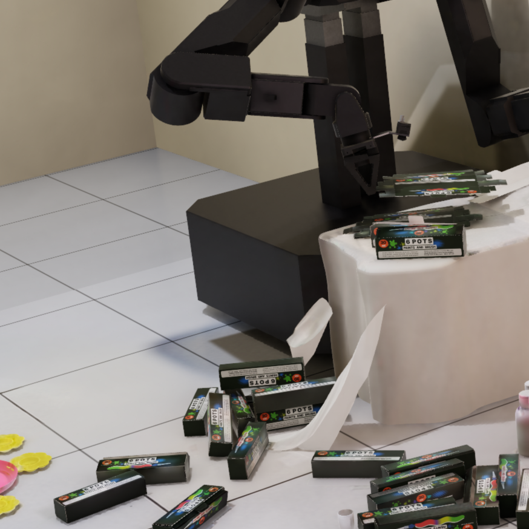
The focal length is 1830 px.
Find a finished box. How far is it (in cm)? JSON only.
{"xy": [406, 239], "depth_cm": 330.0}
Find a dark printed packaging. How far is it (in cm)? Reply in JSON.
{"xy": [393, 186], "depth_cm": 348.0}
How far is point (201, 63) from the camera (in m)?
3.365
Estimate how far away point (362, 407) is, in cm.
347.7
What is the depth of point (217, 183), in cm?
514.5
